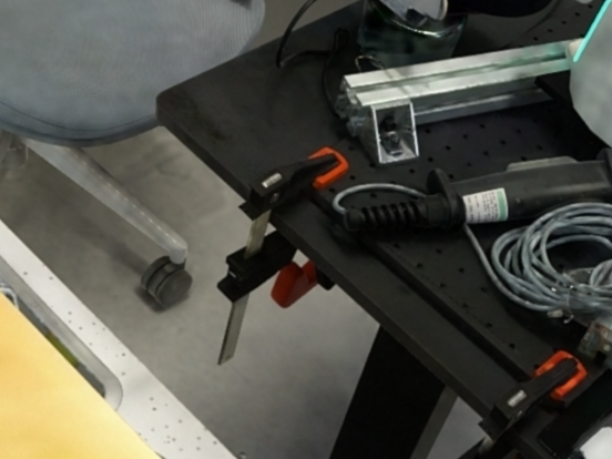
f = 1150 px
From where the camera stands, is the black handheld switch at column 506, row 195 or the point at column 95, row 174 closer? The black handheld switch at column 506, row 195.
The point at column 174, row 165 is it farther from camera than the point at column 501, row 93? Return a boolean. True
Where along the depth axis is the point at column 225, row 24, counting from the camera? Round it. 5 feet.
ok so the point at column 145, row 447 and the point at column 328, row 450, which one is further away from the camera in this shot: The point at column 328, row 450.
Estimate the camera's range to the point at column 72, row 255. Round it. 6 feet.
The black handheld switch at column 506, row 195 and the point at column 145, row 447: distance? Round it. 2 feet.
